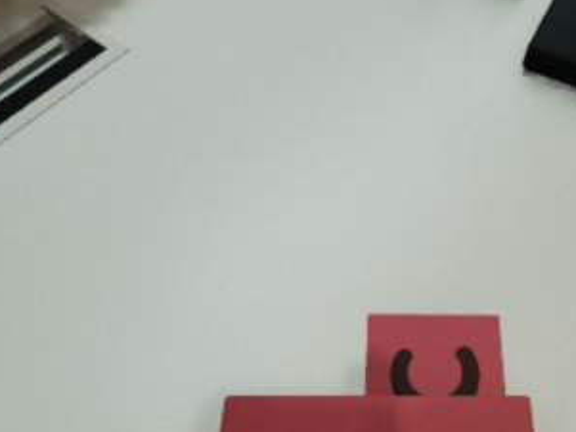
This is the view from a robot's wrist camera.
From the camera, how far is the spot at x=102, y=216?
Roughly 34.8 centimeters.
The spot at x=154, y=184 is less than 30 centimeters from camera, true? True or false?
false
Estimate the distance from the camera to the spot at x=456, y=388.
Maybe 14.4 centimeters.
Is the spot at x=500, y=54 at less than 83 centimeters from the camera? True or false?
true
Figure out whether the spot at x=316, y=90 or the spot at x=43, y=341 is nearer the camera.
Going with the spot at x=43, y=341.
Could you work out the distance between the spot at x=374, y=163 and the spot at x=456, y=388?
About 20.5 centimeters.
